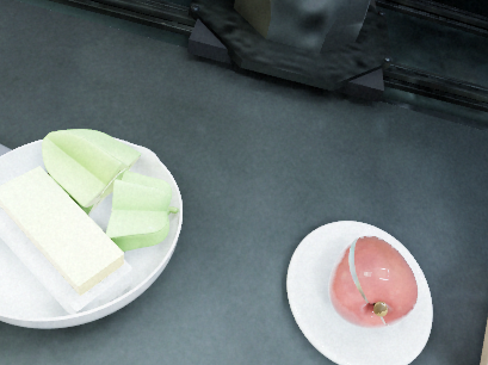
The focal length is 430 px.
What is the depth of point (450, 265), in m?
0.33
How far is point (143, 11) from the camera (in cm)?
40.3
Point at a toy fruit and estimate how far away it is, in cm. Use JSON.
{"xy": [339, 289], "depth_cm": 24.9}
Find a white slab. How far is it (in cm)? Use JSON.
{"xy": [65, 296], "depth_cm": 21.6}
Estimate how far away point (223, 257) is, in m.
0.28
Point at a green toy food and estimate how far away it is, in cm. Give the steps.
Position in the image: (135, 230)
Edges: (137, 249), (148, 176)
Span in pixels = sqrt((148 - 137)^2 + (249 - 176)^2) = 74 px
True span ≈ 4.4 cm
Distance from the camera = focal length * true span / span in pixels = 430 * 4.4 / 74 = 25.6 cm
